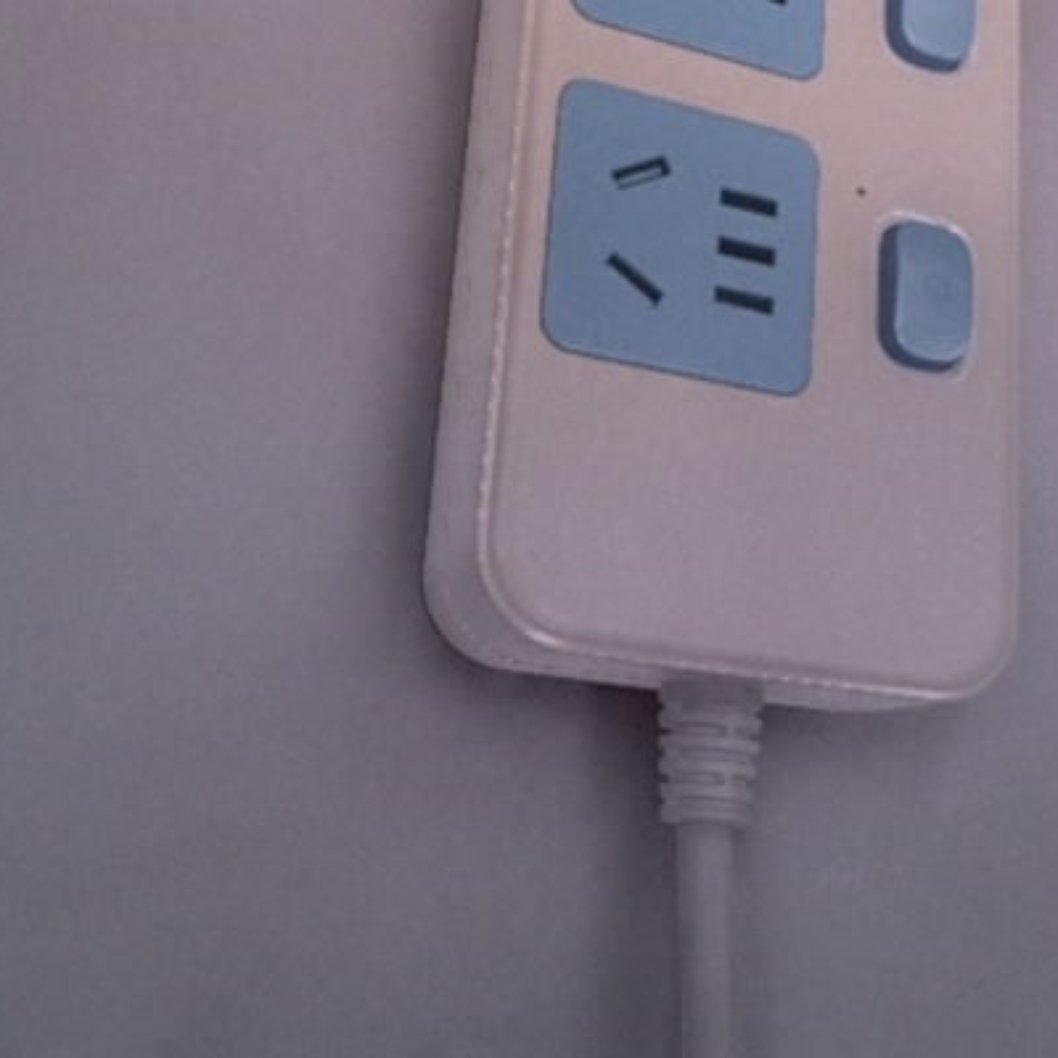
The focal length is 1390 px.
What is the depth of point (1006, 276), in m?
0.178
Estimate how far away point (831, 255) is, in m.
0.170
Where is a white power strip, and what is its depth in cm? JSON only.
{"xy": [622, 458], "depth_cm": 15.5}
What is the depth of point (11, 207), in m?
0.166
